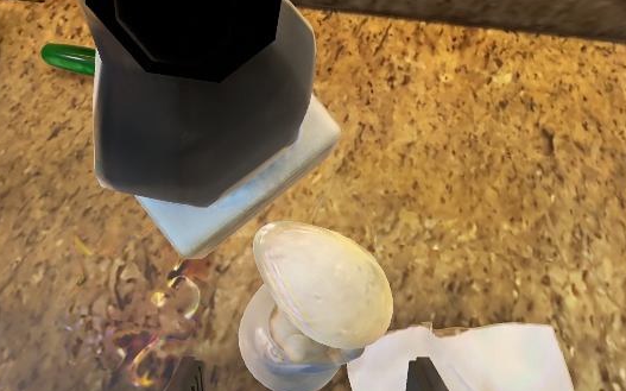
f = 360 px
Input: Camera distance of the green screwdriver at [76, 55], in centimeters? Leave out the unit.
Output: 28
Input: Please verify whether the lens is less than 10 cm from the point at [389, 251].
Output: No
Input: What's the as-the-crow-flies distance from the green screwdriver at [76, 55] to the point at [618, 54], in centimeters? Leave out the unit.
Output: 47
